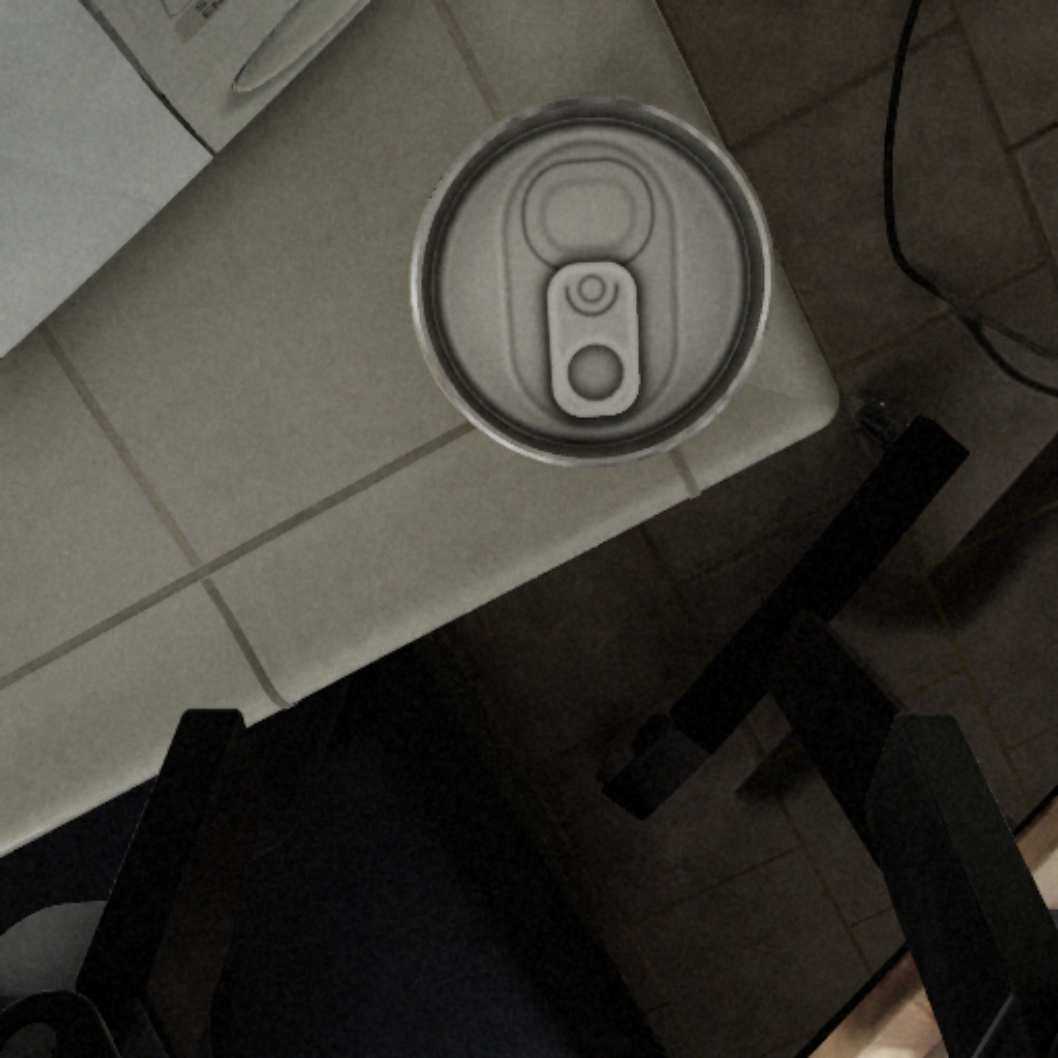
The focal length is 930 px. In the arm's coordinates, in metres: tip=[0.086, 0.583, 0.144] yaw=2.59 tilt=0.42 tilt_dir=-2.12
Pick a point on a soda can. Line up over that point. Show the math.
Soda can: at (532, 267)
Where the gripper would land: (544, 476)
Offset right in the picture ≈ -0.005 m
Offset up in the picture ≈ 0.059 m
Picture right, in the arm's axes = (cos(yaw), sin(yaw)) = (cos(2.59), sin(2.59)) = (-0.852, 0.524)
Picture up, in the arm's axes = (-sin(yaw), cos(yaw)) = (-0.524, -0.852)
Move = offset right × picture right + offset up × picture up = -0.005 × (-0.852, 0.524) + 0.059 × (-0.524, -0.852) = (-0.027, -0.053) m
Target = tip + move = (0.086, 0.583) + (-0.027, -0.053) = (0.059, 0.530) m
Distance to move = √((-0.027)² + (-0.053)²) = 0.059 m
Lined up before moving (within 0.02 m)? 0.059 ≥ 0.02, so no
